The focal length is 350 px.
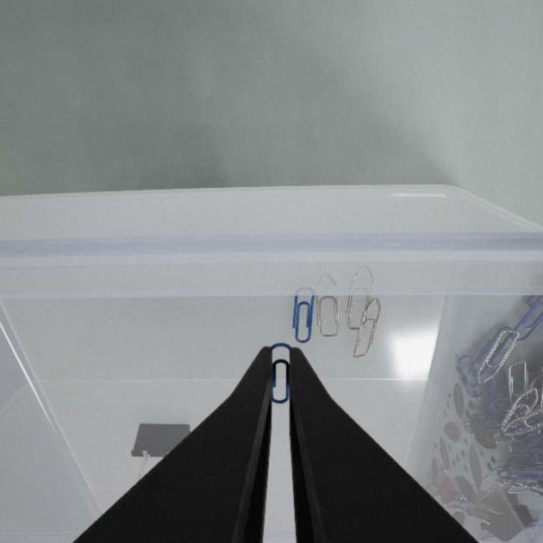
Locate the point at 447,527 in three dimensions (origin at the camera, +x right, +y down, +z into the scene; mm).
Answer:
(22, 32, 44)

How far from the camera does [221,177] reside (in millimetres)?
120

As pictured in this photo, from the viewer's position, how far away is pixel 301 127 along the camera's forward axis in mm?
112

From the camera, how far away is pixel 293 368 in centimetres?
9.3

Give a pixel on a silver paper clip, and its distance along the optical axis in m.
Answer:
(337, 314), 0.142 m

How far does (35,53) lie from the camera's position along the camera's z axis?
0.341ft

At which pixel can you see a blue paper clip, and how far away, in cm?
(310, 314), 14.2 cm

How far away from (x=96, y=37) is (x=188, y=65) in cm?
2.7

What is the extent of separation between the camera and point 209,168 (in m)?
0.12

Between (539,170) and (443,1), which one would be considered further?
(539,170)

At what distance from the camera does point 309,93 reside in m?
0.11

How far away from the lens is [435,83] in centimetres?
10.5

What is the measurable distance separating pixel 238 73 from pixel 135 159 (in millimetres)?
44

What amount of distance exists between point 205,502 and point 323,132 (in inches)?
4.05

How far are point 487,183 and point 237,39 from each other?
0.302 feet

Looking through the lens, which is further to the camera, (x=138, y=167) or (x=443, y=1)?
(x=138, y=167)

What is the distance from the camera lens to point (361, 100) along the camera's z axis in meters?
0.11

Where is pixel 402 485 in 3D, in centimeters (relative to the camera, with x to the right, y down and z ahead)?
(1.9, 3.1, 5.1)
